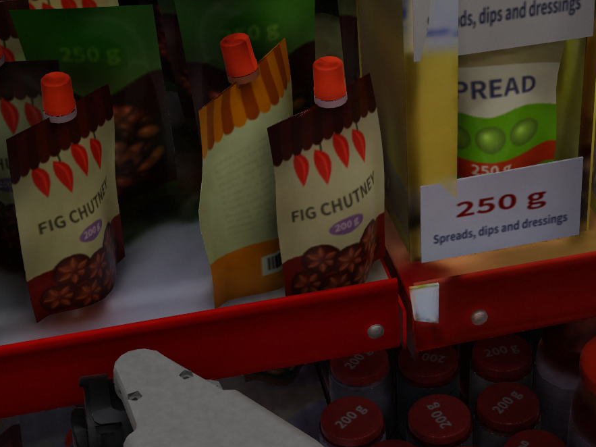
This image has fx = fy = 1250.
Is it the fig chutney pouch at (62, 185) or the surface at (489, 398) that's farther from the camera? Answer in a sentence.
Looking at the fig chutney pouch at (62, 185) and the surface at (489, 398), the one further back is the surface at (489, 398).
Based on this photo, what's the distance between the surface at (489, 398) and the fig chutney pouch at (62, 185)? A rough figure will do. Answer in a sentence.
In the real scene, the surface at (489, 398) and the fig chutney pouch at (62, 185) are separated by 19 inches, point to point.
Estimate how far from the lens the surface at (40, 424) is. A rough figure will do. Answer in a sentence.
The camera sees the surface at (40, 424) at a depth of 48 inches.
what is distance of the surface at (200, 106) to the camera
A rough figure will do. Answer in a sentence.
In this image, the depth of the surface at (200, 106) is roughly 32 inches.
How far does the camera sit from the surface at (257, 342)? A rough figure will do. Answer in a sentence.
The estimated depth of the surface at (257, 342) from the camera is 29 inches.
